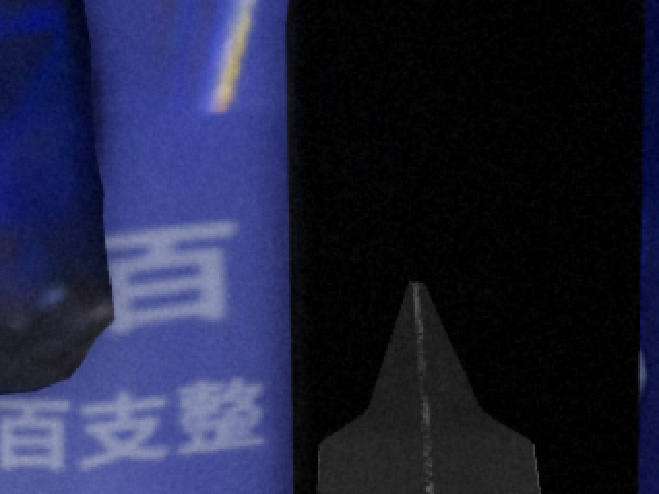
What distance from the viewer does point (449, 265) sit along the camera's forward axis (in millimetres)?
223

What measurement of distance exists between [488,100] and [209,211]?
0.064 meters

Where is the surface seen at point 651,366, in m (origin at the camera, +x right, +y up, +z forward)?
(0.068, -0.025, 0.220)

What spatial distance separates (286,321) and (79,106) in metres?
0.064

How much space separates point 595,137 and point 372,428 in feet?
0.391

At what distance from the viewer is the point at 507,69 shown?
0.218 metres

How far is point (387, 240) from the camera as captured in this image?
0.222m

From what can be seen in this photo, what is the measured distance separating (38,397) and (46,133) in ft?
0.192

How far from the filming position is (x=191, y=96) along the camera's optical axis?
0.736ft

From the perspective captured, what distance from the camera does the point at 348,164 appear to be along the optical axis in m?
0.220

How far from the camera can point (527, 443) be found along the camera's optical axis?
0.391 ft

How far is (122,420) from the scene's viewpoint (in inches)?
9.04

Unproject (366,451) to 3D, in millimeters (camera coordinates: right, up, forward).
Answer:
(4, -23, 119)

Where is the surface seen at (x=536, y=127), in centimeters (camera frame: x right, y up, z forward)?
(4.4, 2.5, 22.0)

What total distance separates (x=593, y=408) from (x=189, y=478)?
0.090m

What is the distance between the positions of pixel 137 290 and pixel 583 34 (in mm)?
109

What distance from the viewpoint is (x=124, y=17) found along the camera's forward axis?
22.1 centimetres

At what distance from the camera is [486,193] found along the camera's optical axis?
221 millimetres
